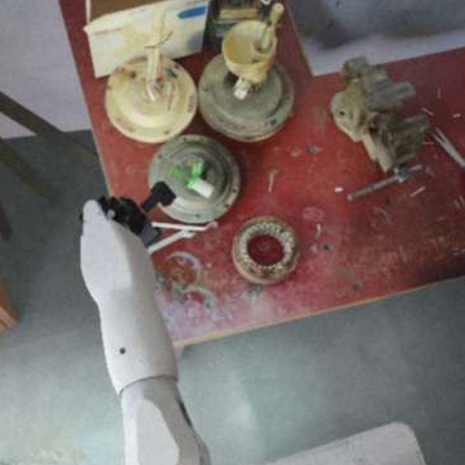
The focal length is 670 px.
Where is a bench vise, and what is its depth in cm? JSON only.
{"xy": [403, 141], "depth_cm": 141.1}
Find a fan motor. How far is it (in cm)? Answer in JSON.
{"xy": [228, 91], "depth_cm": 148.5}
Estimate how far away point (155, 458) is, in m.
0.900
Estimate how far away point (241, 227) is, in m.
1.453
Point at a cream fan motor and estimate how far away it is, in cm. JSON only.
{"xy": [132, 102], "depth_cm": 147.4}
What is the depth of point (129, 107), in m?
1.473
